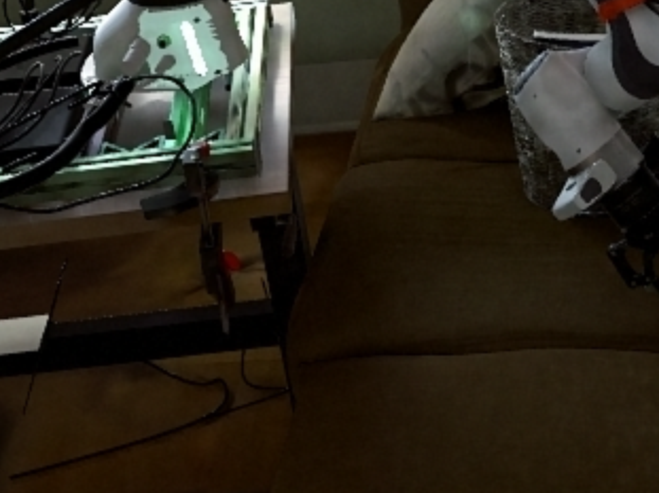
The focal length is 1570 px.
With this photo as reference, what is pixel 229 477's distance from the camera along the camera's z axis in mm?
2630

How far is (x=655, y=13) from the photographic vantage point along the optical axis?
189.9 cm

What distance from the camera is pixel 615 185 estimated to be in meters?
1.911

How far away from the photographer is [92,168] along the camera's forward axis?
1961mm

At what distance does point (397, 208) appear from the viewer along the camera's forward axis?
2.323m

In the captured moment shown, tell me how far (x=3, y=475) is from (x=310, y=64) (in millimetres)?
1289

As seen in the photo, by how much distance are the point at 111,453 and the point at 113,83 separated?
0.906 meters

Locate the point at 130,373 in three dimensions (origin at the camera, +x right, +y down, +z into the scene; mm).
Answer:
(-368, 236, 2941)

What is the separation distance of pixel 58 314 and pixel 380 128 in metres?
0.894

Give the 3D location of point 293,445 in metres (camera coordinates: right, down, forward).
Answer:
(-0.043, 0.239, 1.889)

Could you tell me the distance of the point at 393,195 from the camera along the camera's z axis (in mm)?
2363

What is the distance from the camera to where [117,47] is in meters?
2.087

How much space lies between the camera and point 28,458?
2764mm

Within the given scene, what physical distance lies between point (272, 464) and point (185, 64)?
828mm

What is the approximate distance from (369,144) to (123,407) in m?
0.688

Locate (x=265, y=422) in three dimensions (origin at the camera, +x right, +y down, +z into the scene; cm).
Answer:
(-11.0, 30.7, 274.6)

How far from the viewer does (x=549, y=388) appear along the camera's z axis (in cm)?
190.6

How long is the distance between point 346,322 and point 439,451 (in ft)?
1.116
